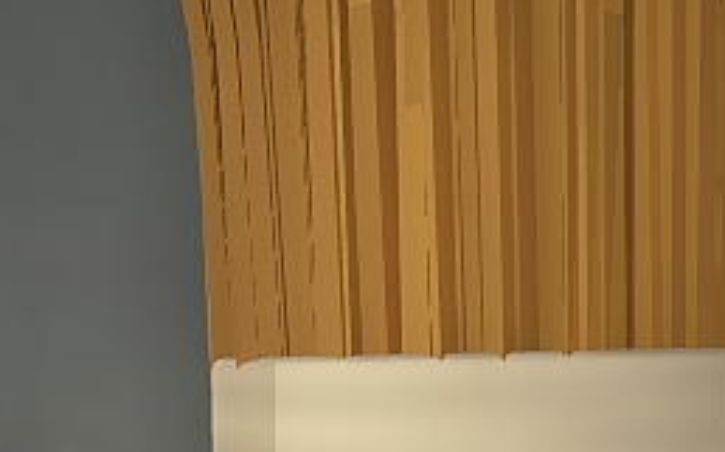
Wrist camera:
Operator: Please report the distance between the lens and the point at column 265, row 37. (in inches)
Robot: 4.1 in
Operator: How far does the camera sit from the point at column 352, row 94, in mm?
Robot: 99 mm
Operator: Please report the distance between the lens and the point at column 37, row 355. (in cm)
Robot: 14.4 cm
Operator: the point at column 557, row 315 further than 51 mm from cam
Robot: yes
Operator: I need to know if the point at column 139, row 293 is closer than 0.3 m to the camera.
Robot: yes
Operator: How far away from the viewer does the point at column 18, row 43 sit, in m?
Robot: 0.145 m
